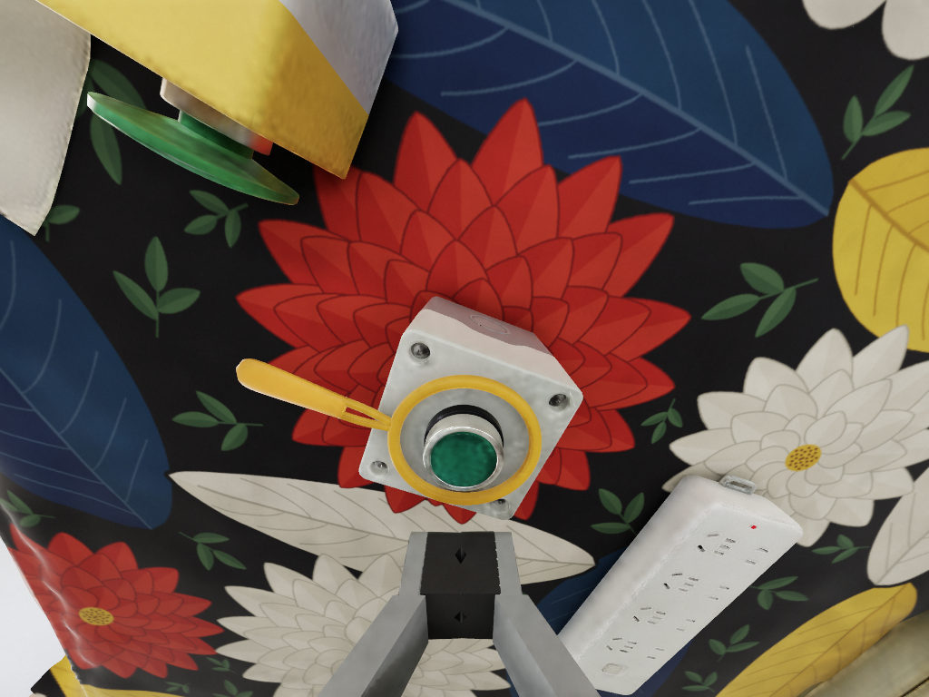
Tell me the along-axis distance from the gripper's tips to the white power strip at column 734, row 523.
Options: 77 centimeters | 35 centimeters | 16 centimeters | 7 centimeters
7 centimeters
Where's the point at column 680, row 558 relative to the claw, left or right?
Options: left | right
right
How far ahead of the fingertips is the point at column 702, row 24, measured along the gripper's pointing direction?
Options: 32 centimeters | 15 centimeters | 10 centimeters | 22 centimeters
10 centimeters
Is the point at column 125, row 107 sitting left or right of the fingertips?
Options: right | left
left
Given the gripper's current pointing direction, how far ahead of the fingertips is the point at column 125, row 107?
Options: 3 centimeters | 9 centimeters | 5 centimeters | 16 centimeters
5 centimeters
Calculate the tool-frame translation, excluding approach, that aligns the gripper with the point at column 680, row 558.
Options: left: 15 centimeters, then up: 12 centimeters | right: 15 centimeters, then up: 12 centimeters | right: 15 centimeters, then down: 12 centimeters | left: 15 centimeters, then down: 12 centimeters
right: 15 centimeters, then down: 12 centimeters
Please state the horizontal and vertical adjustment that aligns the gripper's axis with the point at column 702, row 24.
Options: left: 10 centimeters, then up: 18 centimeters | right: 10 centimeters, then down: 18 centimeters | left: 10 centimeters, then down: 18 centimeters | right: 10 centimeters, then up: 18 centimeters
right: 10 centimeters, then up: 18 centimeters
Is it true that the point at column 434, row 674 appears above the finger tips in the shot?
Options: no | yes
no
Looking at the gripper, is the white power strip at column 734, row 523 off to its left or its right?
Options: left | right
right
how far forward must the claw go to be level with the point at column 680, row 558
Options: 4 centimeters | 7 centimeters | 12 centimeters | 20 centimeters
7 centimeters
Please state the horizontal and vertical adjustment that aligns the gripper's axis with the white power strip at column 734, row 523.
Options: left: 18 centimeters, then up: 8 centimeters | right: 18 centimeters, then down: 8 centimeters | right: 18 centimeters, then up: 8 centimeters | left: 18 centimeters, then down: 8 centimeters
right: 18 centimeters, then down: 8 centimeters
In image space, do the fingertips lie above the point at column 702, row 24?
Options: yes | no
no
